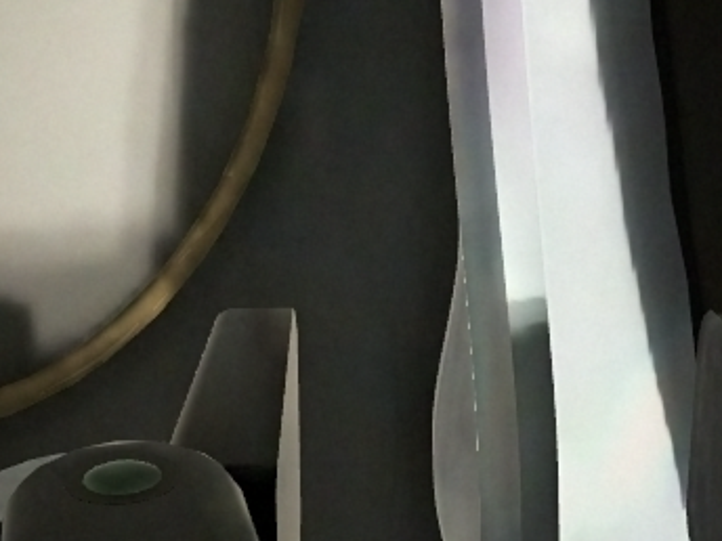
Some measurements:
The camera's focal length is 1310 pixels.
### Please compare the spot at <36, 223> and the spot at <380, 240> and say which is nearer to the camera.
The spot at <36, 223>.

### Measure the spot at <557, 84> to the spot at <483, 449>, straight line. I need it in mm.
60 millimeters.

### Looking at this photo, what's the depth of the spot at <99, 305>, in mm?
137 millimeters.

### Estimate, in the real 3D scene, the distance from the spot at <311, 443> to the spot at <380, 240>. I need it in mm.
25 millimeters.

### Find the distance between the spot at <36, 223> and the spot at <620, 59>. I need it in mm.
76 millimeters.

